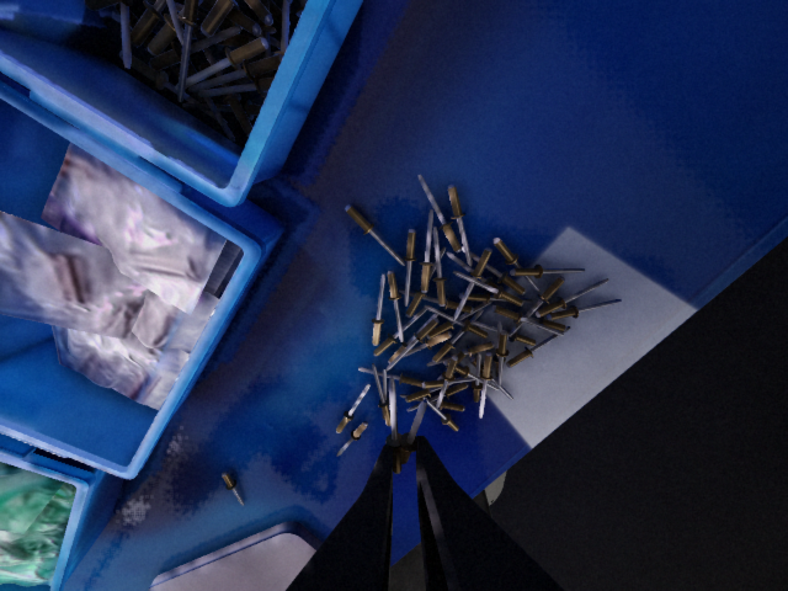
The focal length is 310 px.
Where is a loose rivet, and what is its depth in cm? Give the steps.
Pixel: (410, 243)
Edge pixels: (410, 229), (410, 295)
Span in pixels = 295 − 229 = 66 px
Real span ≈ 3.5 cm
Distance = focal length × real span / span in pixels = 310 × 3.5 / 66 = 16.4 cm
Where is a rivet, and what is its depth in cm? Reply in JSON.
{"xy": [213, 25], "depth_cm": 10.9}
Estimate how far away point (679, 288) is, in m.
0.169
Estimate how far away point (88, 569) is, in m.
0.276
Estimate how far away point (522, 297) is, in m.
0.171
